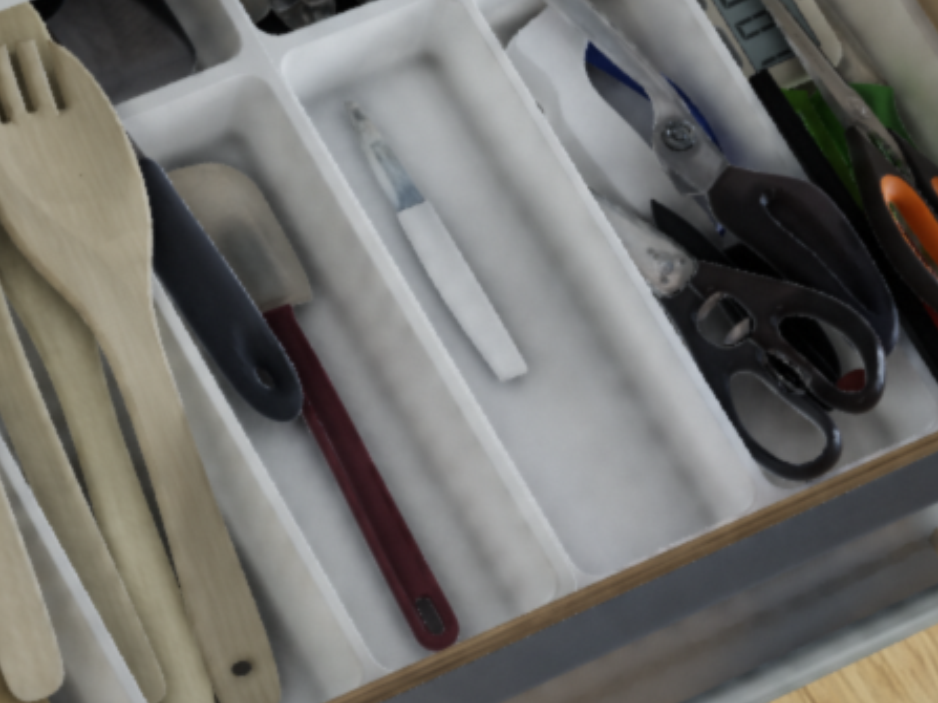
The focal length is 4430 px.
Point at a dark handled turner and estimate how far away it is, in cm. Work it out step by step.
Pixel: (183, 265)
Edges: (174, 300), (228, 264)
Size in the image = sqrt((228 - 174)**2 + (300 - 264)**2) = 65 px
True size ~ 2.7 cm
Distance from the camera = focal length * true size / size in the image = 4430 * 2.7 / 65 = 184.0 cm
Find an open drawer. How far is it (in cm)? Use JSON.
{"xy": [500, 697], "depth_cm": 168.0}
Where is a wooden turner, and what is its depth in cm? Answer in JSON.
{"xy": [32, 657], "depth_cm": 171.5}
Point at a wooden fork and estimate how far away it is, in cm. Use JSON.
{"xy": [59, 206], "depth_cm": 178.6}
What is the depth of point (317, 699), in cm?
177.4
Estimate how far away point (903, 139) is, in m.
1.938
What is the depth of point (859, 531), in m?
1.752
